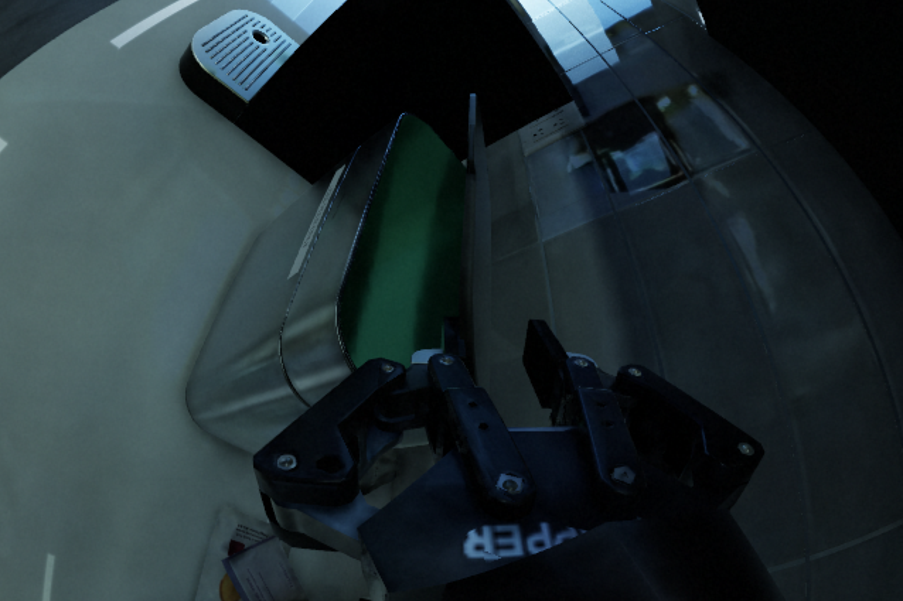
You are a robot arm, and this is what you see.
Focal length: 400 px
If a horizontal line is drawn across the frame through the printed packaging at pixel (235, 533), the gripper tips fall above it.
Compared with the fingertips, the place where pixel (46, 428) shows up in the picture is lower.
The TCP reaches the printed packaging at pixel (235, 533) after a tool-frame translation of 18.6cm to the left, 20.0cm down and 2.6cm forward.
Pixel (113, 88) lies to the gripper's left.
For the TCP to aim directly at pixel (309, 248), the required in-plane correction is 10.0cm to the left and 2.3cm up.
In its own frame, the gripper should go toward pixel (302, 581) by 14.2cm to the left and 27.4cm down.
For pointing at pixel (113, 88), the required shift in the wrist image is up.
